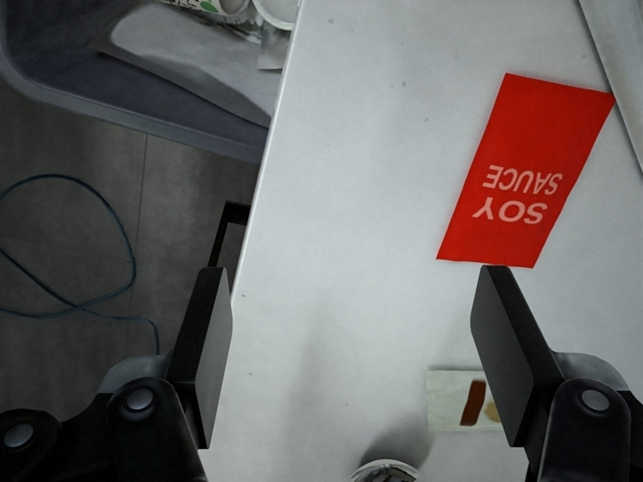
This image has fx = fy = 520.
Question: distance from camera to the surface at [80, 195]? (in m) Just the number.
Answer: 1.201

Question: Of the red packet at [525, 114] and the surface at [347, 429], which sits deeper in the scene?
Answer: surface at [347, 429]

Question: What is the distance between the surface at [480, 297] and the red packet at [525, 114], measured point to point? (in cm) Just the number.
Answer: 10.5

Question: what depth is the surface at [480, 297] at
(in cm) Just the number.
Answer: 12.9

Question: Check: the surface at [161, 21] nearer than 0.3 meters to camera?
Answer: No

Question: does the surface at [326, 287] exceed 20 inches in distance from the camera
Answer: No

